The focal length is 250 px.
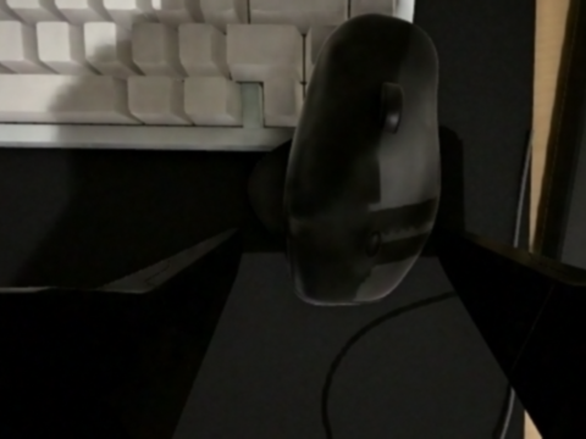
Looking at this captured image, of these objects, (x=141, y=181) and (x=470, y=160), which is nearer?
(x=470, y=160)

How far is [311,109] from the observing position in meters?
0.082

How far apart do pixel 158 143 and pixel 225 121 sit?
3.5cm

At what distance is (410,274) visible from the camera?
13.5 cm

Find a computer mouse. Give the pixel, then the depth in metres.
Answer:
[365, 89], 0.078 metres

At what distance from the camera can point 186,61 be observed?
104mm

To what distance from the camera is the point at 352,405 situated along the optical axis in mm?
147

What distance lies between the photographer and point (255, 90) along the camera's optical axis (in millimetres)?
112

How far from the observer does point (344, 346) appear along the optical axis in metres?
0.144

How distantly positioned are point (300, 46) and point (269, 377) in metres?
0.177

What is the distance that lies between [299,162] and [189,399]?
0.163m

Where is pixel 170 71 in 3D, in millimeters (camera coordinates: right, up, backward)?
(-51, 63, -111)

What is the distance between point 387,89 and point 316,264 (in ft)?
0.204

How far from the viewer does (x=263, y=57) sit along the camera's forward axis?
100mm

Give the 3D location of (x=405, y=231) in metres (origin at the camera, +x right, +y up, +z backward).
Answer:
(0.041, -0.004, -0.083)

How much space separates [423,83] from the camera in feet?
0.267

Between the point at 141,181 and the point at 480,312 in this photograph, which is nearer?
the point at 480,312

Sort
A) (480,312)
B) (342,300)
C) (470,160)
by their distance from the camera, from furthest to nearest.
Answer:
1. (470,160)
2. (342,300)
3. (480,312)
